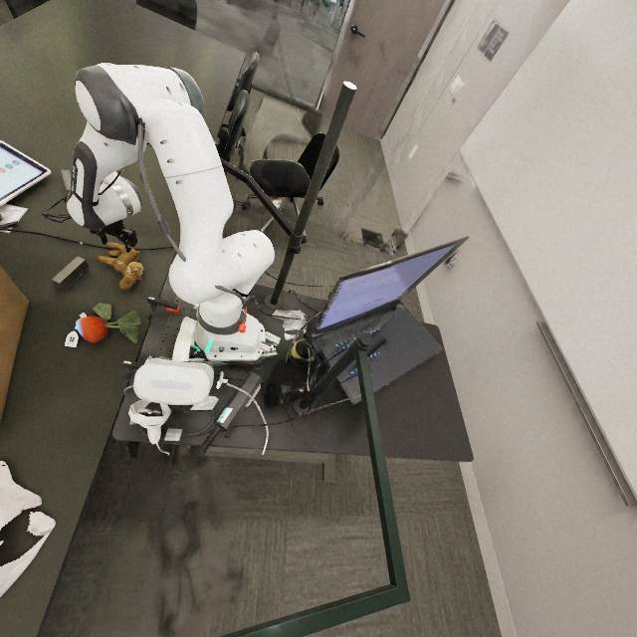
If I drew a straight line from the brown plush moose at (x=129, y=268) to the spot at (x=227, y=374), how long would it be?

58.6 cm

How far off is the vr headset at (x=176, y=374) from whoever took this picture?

66.0 cm

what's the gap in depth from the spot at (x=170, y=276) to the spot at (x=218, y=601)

70.2 cm

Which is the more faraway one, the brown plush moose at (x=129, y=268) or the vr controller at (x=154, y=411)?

The brown plush moose

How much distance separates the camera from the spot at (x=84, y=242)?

115.2 cm

